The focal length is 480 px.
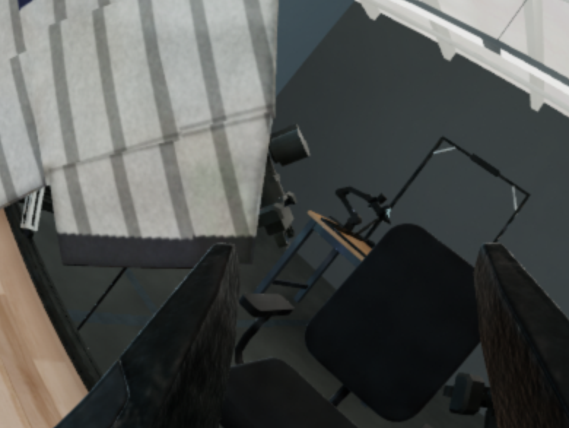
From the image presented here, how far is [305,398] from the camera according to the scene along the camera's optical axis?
54.39 inches

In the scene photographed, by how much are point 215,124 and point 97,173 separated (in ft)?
0.207

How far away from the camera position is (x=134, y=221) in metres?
0.222

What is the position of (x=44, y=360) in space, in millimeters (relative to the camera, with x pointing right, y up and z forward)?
(-276, -174, 490)

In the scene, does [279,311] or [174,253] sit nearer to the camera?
[174,253]

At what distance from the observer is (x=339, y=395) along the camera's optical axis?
59.92 inches

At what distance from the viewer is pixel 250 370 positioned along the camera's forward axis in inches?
52.17

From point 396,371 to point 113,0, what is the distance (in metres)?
1.383

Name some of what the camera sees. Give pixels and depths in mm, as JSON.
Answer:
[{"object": "office chair", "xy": [371, 335], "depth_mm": 1446}]

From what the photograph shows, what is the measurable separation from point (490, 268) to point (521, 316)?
14 millimetres

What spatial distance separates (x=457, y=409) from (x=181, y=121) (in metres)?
0.592

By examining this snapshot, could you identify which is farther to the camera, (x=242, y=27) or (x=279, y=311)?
(x=279, y=311)

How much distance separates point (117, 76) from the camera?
21.4cm

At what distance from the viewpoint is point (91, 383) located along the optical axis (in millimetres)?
498

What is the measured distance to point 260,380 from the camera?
1.309 meters

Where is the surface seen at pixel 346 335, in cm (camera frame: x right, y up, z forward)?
(18.7, -38.5, 147.3)

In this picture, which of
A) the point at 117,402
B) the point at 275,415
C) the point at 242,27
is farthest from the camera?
the point at 275,415

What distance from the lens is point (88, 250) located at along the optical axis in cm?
22.5
